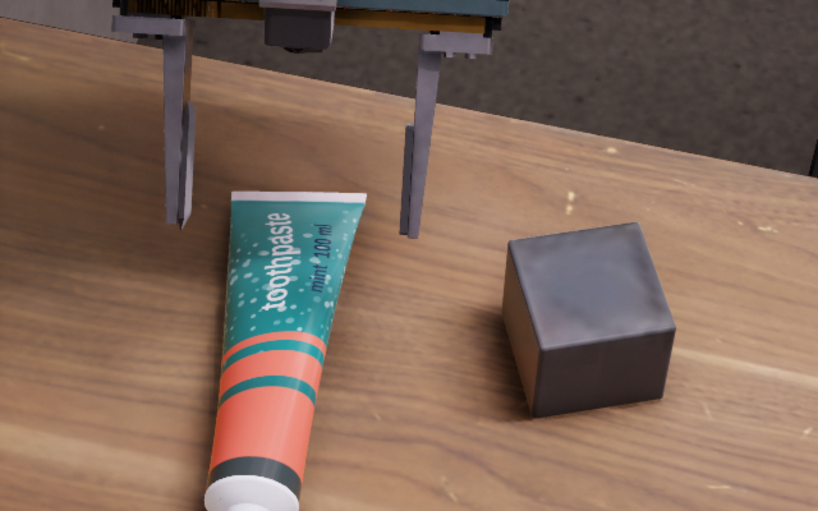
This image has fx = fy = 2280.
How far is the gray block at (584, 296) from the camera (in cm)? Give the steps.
Physical size ≈ 7.1 cm
Endpoints: (574, 231), (602, 407)
Size in pixels = sqrt((602 - 574)^2 + (407 - 231)^2) = 178 px
Distance from the camera = focal length * physical size / size in pixels = 2280 * 7.1 / 178 = 90.9 cm
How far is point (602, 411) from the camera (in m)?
0.919
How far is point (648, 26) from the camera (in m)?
2.276
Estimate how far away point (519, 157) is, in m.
1.003
